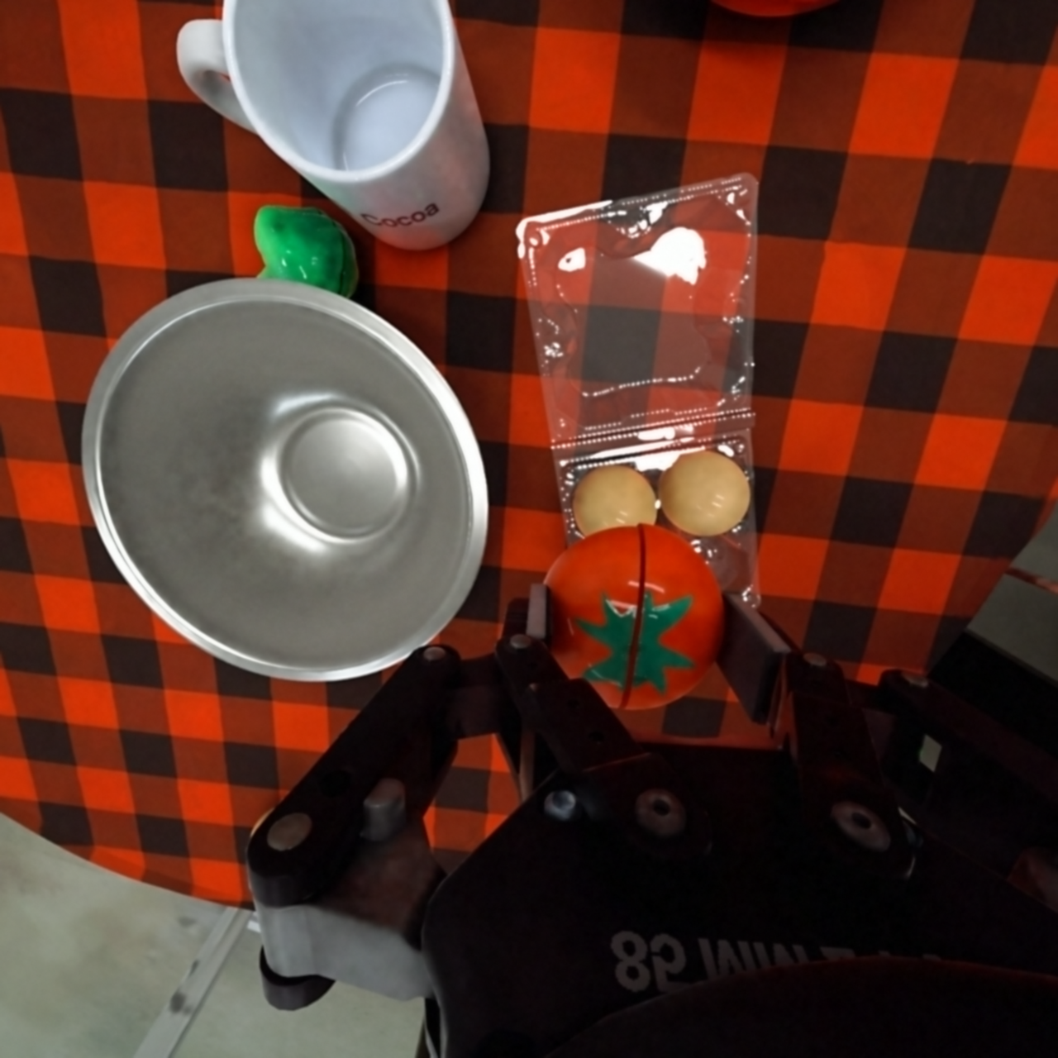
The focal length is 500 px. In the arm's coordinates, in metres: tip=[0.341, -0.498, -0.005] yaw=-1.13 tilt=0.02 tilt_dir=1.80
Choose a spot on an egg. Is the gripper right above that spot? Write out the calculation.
Egg: at (697, 477)
Spot straight below the gripper: (624, 602)
Offset right in the picture ≈ 0.044 m
Offset up in the picture ≈ 0.031 m
Picture right, in the arm's axes = (cos(yaw), sin(yaw)) = (cos(-1.13), sin(-1.13)) = (0.427, -0.904)
Picture up, in the arm's axes = (-sin(yaw), cos(yaw)) = (0.904, 0.427)
Move = offset right × picture right + offset up × picture up = 0.044 × (0.427, -0.904) + 0.031 × (0.904, 0.427) = (0.047, -0.027) m
Target = tip + move = (0.341, -0.498) + (0.047, -0.027) = (0.388, -0.525) m
Distance to move = √(0.047² + (-0.027)²) = 0.054 m
Lined up (within 0.02 m)? 0.054 ≥ 0.02, so no
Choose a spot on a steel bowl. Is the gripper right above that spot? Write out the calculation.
Steel bowl: at (248, 407)
Spot straight below the gripper: (624, 602)
Offset right in the picture ≈ -0.207 m
Offset up in the picture ≈ 0.049 m
Picture right, in the arm's axes = (cos(yaw), sin(yaw)) = (cos(-1.13), sin(-1.13)) = (0.427, -0.904)
Picture up, in the arm's axes = (-sin(yaw), cos(yaw)) = (0.904, 0.427)
Move = offset right × picture right + offset up × picture up = -0.207 × (0.427, -0.904) + 0.049 × (0.904, 0.427) = (-0.044, 0.208) m
Target = tip + move = (0.341, -0.498) + (-0.044, 0.208) = (0.297, -0.290) m
Distance to move = √((-0.044)² + 0.208²) = 0.213 m
Lined up (within 0.02 m)? 0.213 ≥ 0.02, so no
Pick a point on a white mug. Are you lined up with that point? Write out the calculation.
White mug: at (354, 80)
Spot straight below the gripper: (624, 602)
Offset right in the picture ≈ -0.135 m
Offset up in the picture ≈ 0.208 m
Picture right, in the arm's axes = (cos(yaw), sin(yaw)) = (cos(-1.13), sin(-1.13)) = (0.427, -0.904)
Picture up, in the arm's axes = (-sin(yaw), cos(yaw)) = (0.904, 0.427)
Move = offset right × picture right + offset up × picture up = -0.135 × (0.427, -0.904) + 0.208 × (0.904, 0.427) = (0.130, 0.211) m
Target = tip + move = (0.341, -0.498) + (0.130, 0.211) = (0.471, -0.287) m
Distance to move = √(0.130² + 0.211²) = 0.248 m
Lined up (within 0.02 m)? 0.248 ≥ 0.02, so no
